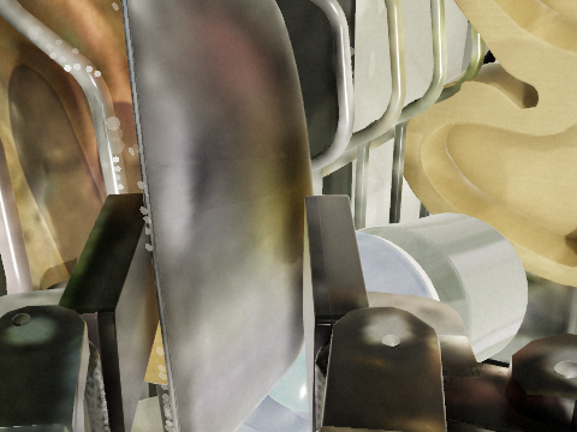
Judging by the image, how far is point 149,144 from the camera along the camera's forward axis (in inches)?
5.17

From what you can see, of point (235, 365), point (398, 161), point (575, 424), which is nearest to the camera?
point (575, 424)

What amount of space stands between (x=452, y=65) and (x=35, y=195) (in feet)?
1.183

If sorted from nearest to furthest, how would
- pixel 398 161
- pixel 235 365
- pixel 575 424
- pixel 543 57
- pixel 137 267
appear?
pixel 575 424
pixel 137 267
pixel 235 365
pixel 543 57
pixel 398 161

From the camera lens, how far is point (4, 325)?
9.8 centimetres

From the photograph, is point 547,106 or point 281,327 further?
point 547,106

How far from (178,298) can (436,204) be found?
248 millimetres

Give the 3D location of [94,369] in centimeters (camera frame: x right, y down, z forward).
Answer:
(-2.2, 1.7, 10.1)

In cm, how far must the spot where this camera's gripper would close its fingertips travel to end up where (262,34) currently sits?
4.2

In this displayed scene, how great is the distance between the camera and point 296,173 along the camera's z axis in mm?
155

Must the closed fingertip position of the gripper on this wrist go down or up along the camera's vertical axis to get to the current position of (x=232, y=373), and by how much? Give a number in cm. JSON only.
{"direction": "down", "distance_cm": 2.0}

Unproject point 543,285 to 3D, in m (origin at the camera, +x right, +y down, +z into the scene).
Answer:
(0.116, 0.031, 0.408)

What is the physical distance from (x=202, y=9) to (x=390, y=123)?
146mm

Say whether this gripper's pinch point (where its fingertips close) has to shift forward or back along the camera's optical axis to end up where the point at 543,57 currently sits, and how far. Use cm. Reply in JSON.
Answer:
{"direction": "forward", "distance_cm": 16.4}

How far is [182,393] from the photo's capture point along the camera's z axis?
0.143m

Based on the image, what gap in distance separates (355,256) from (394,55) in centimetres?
16.8

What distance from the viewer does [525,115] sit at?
12.73 inches

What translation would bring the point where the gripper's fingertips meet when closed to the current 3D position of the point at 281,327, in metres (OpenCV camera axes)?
(0.008, 0.013, 0.018)

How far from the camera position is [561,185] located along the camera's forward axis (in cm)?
34.8

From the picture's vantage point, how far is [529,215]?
0.365 meters

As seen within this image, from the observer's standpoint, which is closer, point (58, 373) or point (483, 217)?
point (58, 373)

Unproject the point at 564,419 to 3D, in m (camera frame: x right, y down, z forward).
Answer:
(0.028, 0.020, 0.090)

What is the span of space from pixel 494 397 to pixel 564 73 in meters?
0.233

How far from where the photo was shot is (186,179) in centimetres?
13.6

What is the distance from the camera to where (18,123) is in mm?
210

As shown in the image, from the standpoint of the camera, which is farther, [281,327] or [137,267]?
[281,327]
